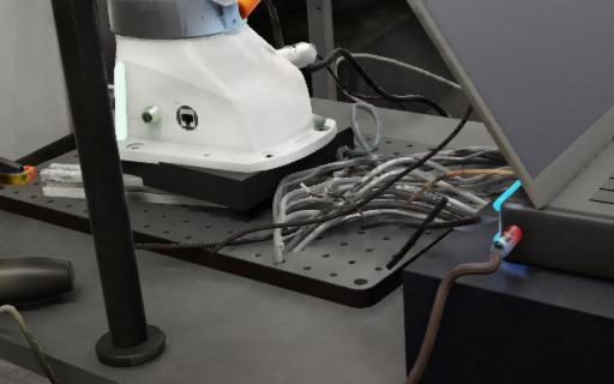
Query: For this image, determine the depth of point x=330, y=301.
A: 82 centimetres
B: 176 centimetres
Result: A: 82 centimetres
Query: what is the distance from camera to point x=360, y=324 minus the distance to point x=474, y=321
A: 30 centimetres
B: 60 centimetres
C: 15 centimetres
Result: C: 15 centimetres
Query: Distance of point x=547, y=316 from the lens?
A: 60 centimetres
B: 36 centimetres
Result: A: 60 centimetres
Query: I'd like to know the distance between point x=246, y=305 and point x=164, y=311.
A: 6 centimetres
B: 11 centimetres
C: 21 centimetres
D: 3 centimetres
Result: A: 6 centimetres
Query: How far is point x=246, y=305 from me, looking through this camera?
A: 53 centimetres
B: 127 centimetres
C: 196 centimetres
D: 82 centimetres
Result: D: 82 centimetres
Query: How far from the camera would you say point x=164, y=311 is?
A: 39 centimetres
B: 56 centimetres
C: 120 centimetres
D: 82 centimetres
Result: D: 82 centimetres
